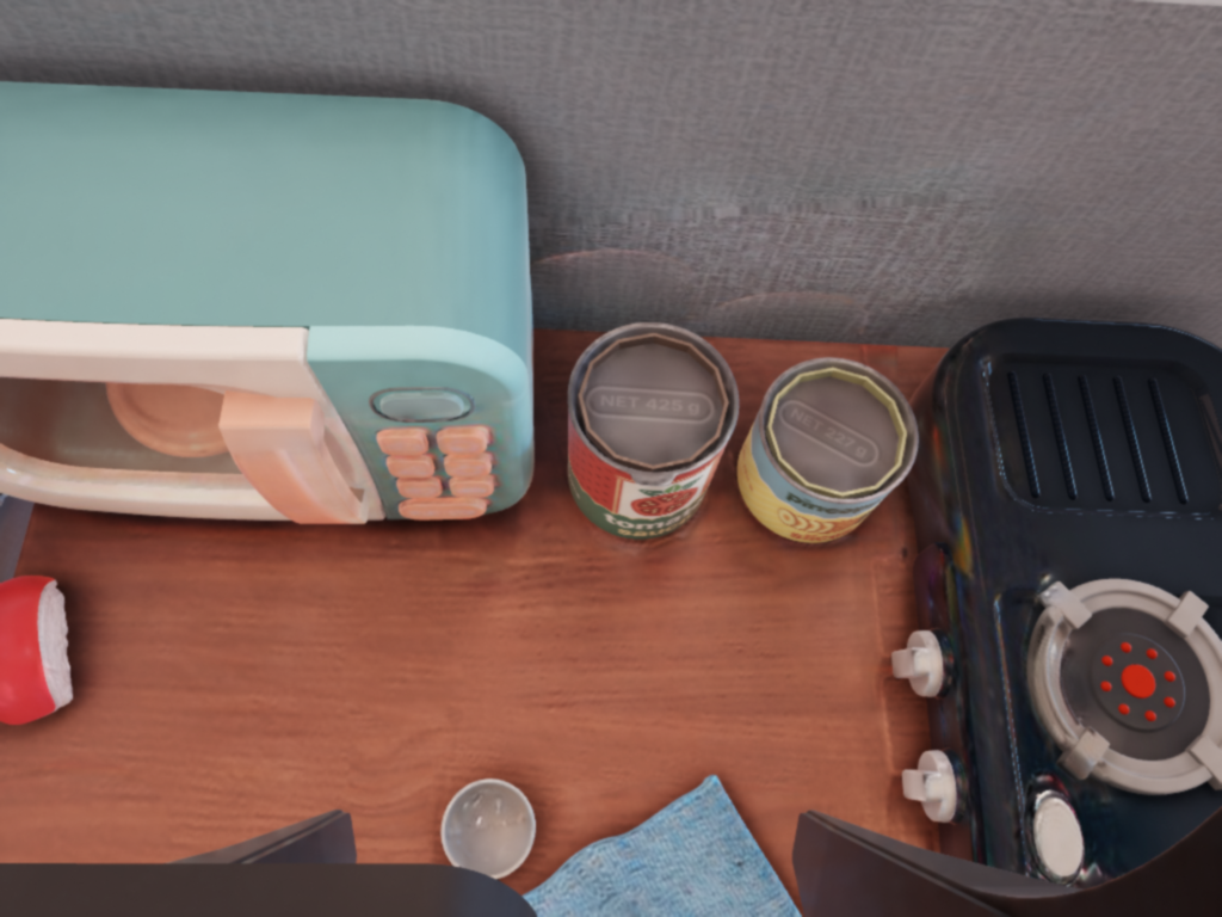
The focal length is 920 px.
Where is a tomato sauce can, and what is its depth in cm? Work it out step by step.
Location: (647, 514)
Opposite edges: (568, 469), (702, 500)
Apparent span = sqrt((702 - 568)^2 + (500 - 469)^2) = 138 px
Actual span ≈ 6.0 cm
Distance = focal length * actual span / apparent span = 920 * 6.0 / 138 = 40.0 cm
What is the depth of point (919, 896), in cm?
10.3
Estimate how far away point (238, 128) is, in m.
0.30
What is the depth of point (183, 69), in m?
0.32
